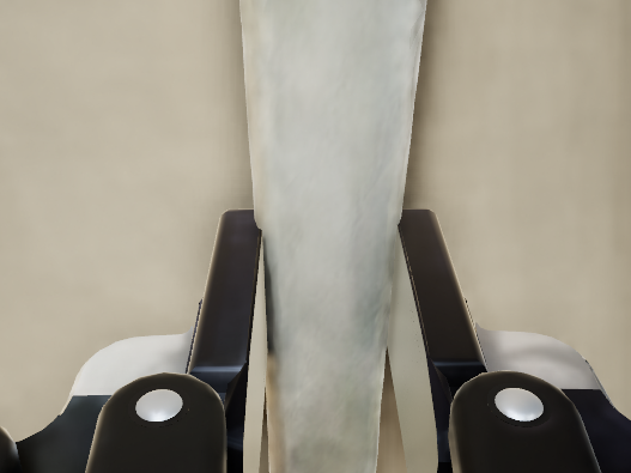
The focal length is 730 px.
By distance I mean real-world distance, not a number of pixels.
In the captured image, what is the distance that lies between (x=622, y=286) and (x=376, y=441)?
0.06m

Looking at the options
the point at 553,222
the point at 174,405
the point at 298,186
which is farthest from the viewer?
the point at 553,222

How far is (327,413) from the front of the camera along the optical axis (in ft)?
0.38

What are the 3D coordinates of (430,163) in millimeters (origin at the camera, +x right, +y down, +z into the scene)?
(19, -12, 118)

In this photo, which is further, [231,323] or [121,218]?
[121,218]

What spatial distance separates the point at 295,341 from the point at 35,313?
4.5cm

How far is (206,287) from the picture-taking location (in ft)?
0.29

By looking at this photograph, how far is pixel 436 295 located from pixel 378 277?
18mm

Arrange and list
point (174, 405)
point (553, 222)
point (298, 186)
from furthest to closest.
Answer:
point (553, 222) → point (298, 186) → point (174, 405)

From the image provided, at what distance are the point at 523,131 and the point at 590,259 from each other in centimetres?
3.1

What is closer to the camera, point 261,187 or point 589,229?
point 261,187

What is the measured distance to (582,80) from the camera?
0.380ft

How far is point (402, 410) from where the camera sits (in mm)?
96

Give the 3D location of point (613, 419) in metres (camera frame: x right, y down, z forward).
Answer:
(0.030, 0.018, 0.074)

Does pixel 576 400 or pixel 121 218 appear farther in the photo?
pixel 121 218

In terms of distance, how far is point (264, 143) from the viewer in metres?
0.09

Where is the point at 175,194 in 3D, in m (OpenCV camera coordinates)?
(-0.022, -0.007, 0.113)

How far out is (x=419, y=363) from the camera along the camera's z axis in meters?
0.08

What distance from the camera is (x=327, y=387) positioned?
0.11 m

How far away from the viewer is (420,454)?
8.1 cm

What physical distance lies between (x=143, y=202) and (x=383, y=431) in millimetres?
69

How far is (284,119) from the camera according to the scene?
90 millimetres
